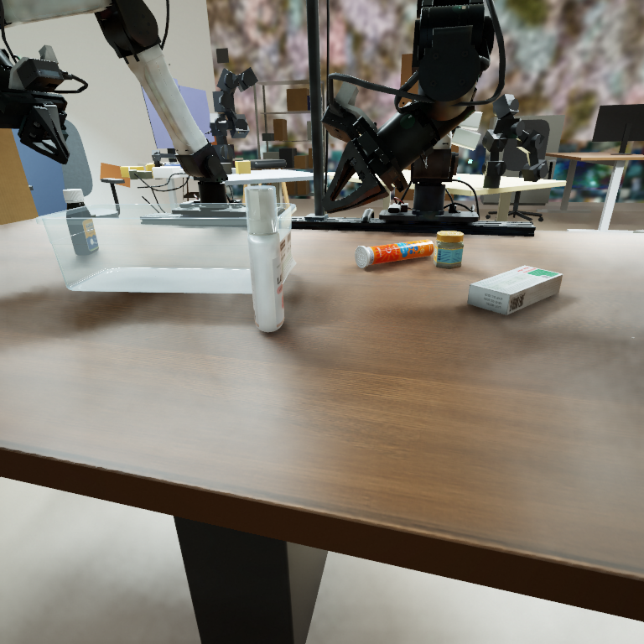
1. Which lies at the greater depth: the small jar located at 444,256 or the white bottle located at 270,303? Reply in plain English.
The small jar, I'd say.
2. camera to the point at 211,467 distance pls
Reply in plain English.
About 25 cm from the camera.
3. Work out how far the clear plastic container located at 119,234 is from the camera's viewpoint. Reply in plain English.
Around 51 cm.
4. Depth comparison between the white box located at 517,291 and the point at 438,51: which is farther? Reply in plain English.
My answer is the white box located at 517,291.
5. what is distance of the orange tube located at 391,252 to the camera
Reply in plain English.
It's roughly 64 cm from the lens.
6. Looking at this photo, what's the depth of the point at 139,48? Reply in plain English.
It's 76 cm away.
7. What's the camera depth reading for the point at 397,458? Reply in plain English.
The point at 397,458 sits about 26 cm away.
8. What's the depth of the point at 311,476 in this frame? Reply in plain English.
Its depth is about 24 cm.
